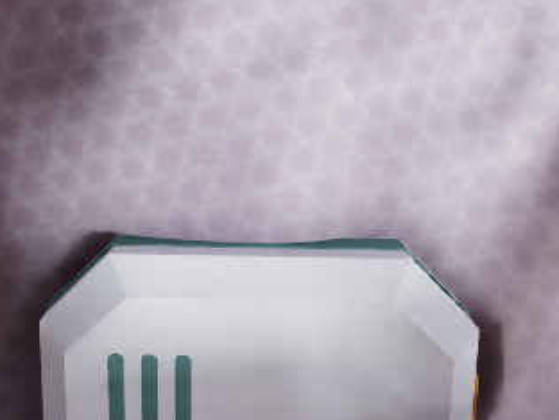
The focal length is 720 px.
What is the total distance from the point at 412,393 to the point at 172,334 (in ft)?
0.108

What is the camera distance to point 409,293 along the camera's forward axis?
0.321 ft

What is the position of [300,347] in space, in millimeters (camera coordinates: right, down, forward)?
(3, 18, 97)

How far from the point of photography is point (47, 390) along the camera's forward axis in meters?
0.100

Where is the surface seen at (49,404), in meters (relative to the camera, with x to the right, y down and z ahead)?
(-0.032, 0.027, 0.101)

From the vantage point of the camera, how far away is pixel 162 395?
0.098 m

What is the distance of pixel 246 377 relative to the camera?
0.098 metres

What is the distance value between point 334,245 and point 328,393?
20mm

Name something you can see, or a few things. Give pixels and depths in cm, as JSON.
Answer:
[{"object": "white case", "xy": [310, 361], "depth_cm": 9.8}]

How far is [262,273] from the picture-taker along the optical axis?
0.097 meters

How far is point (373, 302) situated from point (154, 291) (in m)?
0.029

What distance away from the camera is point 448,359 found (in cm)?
9.8

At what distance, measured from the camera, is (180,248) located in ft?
0.331

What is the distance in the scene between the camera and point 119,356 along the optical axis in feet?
0.315
